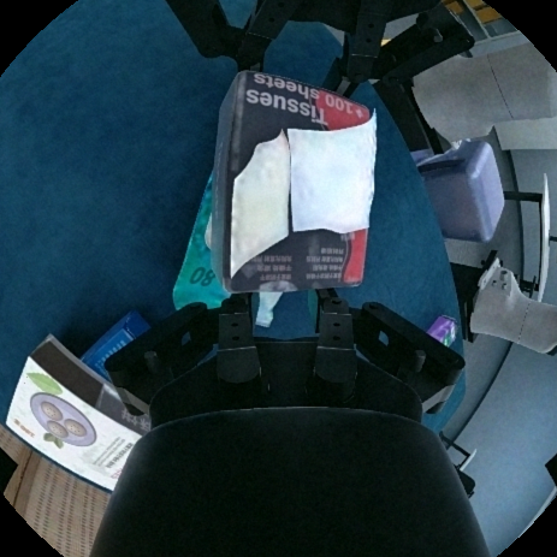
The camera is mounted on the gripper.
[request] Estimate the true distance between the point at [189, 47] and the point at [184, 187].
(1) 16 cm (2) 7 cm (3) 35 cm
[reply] 1
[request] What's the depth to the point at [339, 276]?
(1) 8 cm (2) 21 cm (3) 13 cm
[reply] 3
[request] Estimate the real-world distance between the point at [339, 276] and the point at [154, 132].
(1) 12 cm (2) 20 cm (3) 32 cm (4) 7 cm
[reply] 2
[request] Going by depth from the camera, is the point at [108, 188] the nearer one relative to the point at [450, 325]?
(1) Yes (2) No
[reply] 1
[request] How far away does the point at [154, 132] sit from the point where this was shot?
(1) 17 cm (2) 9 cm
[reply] 1
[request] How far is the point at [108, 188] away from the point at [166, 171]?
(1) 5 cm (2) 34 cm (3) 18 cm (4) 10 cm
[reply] 1
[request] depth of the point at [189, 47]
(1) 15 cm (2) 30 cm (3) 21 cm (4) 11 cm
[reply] 1
